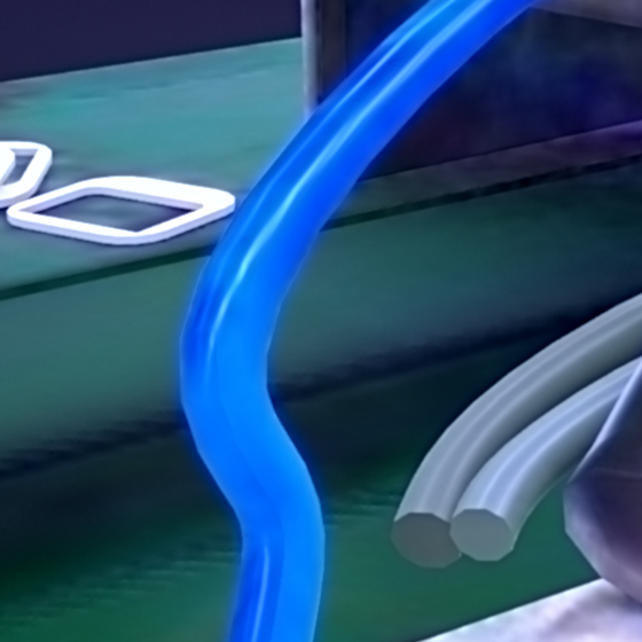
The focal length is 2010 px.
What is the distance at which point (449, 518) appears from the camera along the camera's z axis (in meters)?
0.297

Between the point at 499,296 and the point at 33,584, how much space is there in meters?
0.305

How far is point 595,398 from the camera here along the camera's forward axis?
31.9 cm

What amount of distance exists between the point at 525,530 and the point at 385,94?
39.7cm

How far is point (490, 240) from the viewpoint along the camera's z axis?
2.965ft

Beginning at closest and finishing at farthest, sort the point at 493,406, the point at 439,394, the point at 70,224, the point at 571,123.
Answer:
1. the point at 493,406
2. the point at 439,394
3. the point at 70,224
4. the point at 571,123

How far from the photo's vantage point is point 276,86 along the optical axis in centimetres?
120.3

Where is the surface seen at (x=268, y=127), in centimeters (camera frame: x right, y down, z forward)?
(-2.8, -10.5, 110.1)

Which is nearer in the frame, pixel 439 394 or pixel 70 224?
pixel 439 394

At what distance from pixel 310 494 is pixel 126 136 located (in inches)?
35.53

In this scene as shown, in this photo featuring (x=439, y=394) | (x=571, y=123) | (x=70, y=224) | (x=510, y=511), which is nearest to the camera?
(x=510, y=511)

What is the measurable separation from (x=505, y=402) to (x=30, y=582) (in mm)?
292

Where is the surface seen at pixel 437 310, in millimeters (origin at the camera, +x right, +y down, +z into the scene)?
(47, -4, 810)

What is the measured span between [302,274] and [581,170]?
211 millimetres

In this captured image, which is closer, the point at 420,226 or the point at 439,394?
the point at 439,394

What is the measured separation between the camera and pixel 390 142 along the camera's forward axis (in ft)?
3.259

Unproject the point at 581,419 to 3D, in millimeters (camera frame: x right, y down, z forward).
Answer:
(41, 15, 314)

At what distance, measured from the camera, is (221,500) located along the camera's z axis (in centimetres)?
63.3

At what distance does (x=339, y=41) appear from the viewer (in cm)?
95.2

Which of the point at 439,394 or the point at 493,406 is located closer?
the point at 493,406

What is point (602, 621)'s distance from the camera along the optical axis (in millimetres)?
315

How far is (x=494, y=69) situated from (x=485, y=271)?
197mm

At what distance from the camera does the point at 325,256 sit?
34.84 inches
